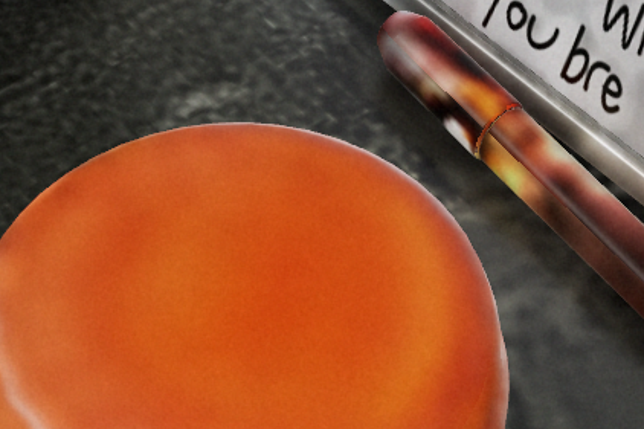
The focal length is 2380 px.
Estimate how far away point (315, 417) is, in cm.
30.2
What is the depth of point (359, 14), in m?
0.59
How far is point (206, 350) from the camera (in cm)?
30.7
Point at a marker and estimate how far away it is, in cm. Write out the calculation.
Pixel: (637, 252)
Opposite edges: (575, 251), (622, 203)
Apparent size = sqrt((622 - 575)^2 + (251 - 203)^2) = 67 px
Actual size: about 1.5 cm
Depth = focal length * actual size / apparent size = 2380 * 1.5 / 67 = 53.3 cm
